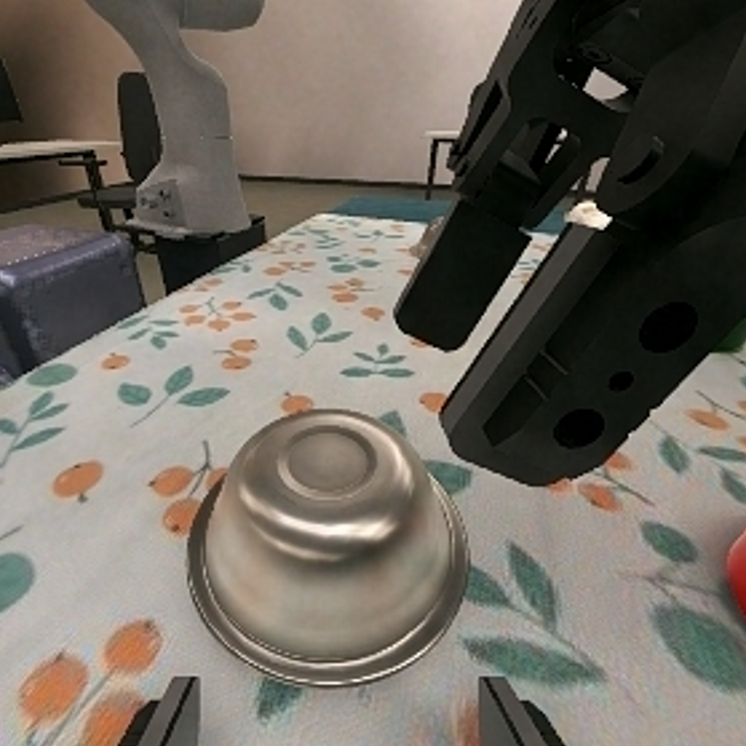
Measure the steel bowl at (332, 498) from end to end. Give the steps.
True size ≈ 10.5 cm
Opposite edges: (230, 654), (422, 462)
Size in the image = sqrt((422 - 230)^2 + (654 - 462)^2) = 272 px
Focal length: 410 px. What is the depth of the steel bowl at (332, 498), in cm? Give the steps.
Distance = focal length * true size / size in the image = 410 * 10.5 / 272 = 15.8 cm
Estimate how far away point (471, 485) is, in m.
0.220
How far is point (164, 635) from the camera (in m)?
0.159
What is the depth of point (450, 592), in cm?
17.0
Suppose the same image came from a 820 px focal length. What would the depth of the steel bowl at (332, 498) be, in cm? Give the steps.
Distance = focal length * true size / size in the image = 820 * 10.5 / 272 = 31.7 cm
